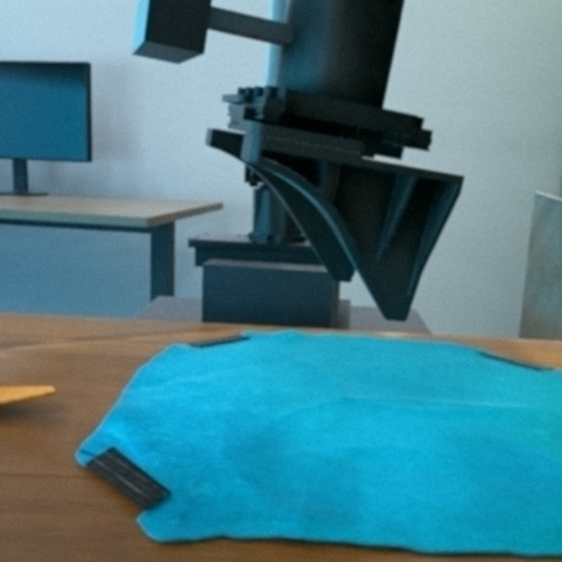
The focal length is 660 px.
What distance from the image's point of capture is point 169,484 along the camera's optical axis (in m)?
0.301

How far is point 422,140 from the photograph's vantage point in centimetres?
31.7

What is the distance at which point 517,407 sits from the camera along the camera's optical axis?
40.8cm

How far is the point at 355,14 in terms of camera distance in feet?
0.990

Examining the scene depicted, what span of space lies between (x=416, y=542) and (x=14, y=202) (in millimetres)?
2089

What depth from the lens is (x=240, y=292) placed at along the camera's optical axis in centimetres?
70.2

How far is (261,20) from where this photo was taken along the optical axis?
1.014 feet

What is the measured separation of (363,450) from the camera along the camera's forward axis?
1.124 ft

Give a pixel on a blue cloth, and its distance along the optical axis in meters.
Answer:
(202, 411), 0.387 meters

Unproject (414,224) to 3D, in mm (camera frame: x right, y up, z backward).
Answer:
(65, 28, -319)

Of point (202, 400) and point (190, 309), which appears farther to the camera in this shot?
point (190, 309)

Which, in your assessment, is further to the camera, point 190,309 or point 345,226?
point 190,309

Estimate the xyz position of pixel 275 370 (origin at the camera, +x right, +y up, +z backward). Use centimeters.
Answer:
(-0.4, -6.4, -46.9)

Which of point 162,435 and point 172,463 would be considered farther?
point 162,435

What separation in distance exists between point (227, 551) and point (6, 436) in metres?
0.157

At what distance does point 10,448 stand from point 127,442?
0.192ft

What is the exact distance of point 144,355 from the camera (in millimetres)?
498

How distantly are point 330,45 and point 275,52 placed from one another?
12.97 inches
